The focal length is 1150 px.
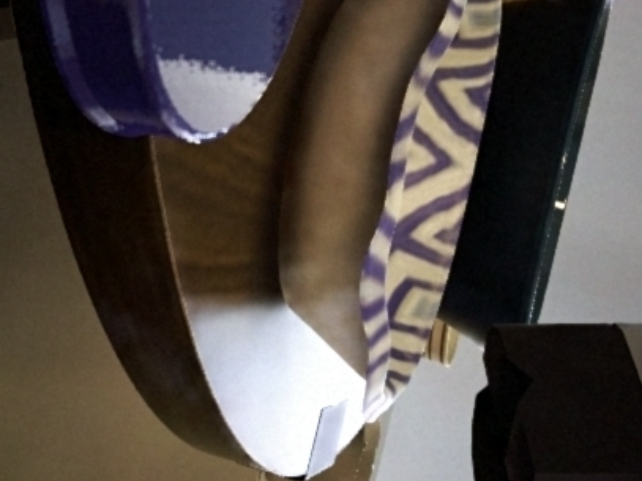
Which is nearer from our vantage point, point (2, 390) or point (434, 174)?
point (434, 174)

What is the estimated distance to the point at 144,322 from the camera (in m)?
0.268

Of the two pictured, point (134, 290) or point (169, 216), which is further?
point (134, 290)

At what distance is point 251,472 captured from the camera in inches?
46.39

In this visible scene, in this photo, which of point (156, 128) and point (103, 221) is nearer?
point (156, 128)

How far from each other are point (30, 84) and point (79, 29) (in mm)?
53

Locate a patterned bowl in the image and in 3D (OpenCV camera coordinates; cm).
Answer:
[355,144], at (0.9, -2.4, 28.9)

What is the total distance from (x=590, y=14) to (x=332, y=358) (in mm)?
163

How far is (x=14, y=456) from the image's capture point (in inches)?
48.55

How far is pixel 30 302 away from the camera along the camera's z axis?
125.2cm

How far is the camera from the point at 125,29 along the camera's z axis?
16.3 centimetres

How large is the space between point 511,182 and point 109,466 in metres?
0.872

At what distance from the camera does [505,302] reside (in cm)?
44.6

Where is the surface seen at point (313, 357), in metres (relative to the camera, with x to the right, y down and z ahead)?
(-0.003, 0.041, 0.403)

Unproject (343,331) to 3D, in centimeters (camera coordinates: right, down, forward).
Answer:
(0.6, 2.5, 31.3)

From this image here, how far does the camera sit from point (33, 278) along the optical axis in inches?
49.41

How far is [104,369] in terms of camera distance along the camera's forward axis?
48.21 inches

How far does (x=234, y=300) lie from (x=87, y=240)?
57mm
